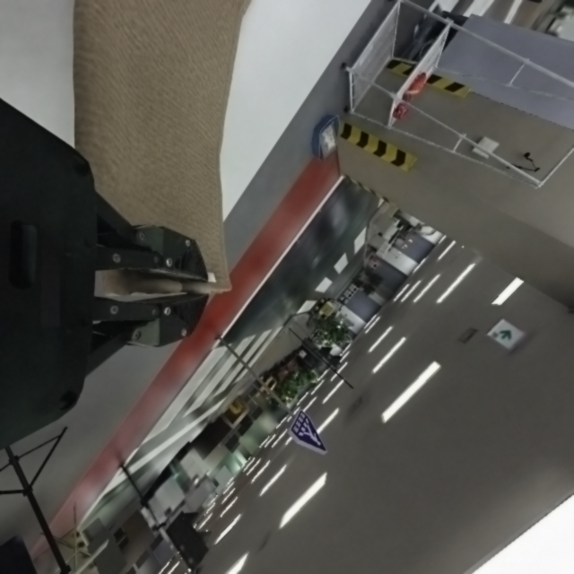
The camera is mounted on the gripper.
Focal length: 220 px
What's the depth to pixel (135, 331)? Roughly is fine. 10 cm.
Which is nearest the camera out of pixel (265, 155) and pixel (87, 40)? Pixel (87, 40), it seems.
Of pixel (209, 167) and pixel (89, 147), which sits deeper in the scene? Pixel (209, 167), by depth.
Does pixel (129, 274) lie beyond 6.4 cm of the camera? yes
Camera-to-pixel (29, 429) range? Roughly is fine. Estimated at 5 cm.
